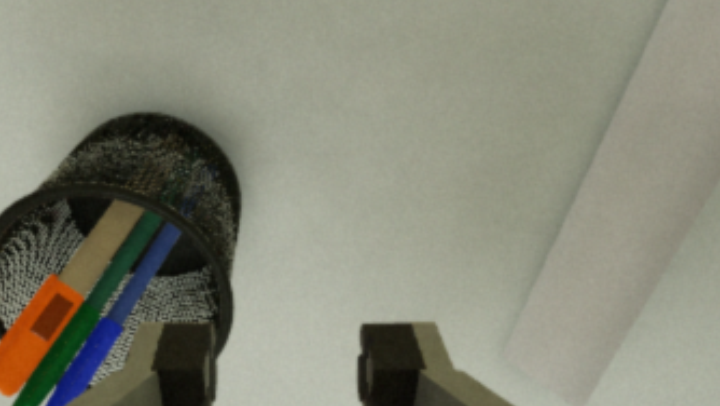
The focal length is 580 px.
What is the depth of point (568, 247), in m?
0.29
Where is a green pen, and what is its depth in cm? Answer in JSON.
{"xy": [35, 396], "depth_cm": 20.6}
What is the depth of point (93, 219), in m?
0.29
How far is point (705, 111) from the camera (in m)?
0.24
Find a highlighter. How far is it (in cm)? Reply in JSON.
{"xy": [72, 279], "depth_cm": 22.2}
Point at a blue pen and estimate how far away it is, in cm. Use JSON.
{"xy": [89, 353], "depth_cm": 22.2}
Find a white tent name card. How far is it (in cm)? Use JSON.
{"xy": [591, 283], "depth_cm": 28.7}
